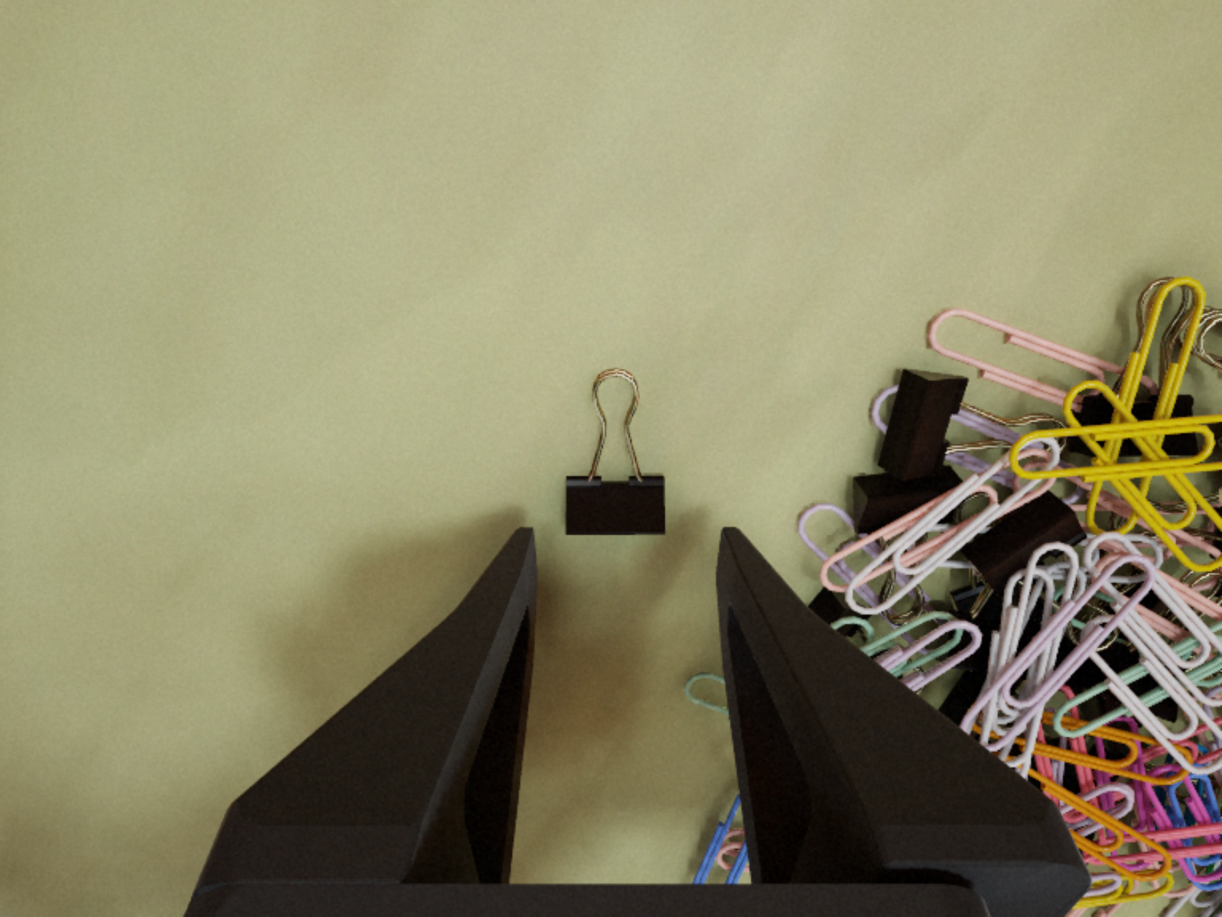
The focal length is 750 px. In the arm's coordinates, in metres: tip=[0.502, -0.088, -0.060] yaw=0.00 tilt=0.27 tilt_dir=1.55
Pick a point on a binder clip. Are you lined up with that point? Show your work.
Binder clip: at (610, 507)
Going straight down, the gripper lands at: (626, 534)
Error right in the picture: about -0.004 m
Error up in the picture: about 0.005 m
Picture right, in the arm's axes = (cos(yaw), sin(yaw)) = (cos(0.00), sin(0.00)) = (1.000, 0.000)
Picture up, in the arm's axes = (-sin(yaw), cos(yaw)) = (0.000, 1.000)
Move = error right * picture right + error up * picture up = -0.004 * (1.000, 0.000) + 0.005 * (0.000, 1.000) = (-0.004, 0.005) m
Goal = tip + move = (0.502, -0.088) + (-0.004, 0.005) = (0.498, -0.083) m
Distance to move = sqrt((-0.004)^2 + 0.005^2) = 0.006 m
Lined up (within 0.02 m)? 0.006 < 0.02, so yes
